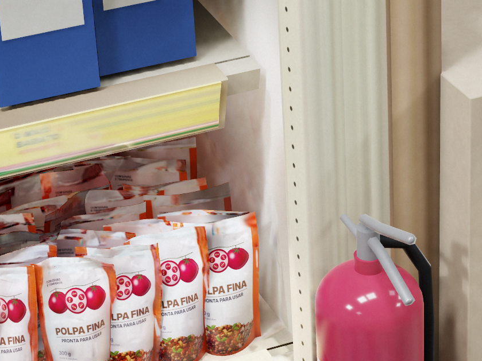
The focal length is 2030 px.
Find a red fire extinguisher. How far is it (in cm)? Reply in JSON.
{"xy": [354, 314], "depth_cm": 220.4}
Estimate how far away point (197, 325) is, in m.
2.50
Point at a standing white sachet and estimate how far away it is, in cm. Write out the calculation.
Pixel: (77, 341)
Edges: (41, 331), (110, 320)
Span in pixels = sqrt((110 - 41)^2 + (331 - 320)^2) = 70 px
Actual span: about 8.6 cm
Depth = focal length * actual span / span in pixels = 2030 * 8.6 / 70 = 249.4 cm
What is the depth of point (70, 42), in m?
2.33
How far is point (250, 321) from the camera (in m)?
2.54
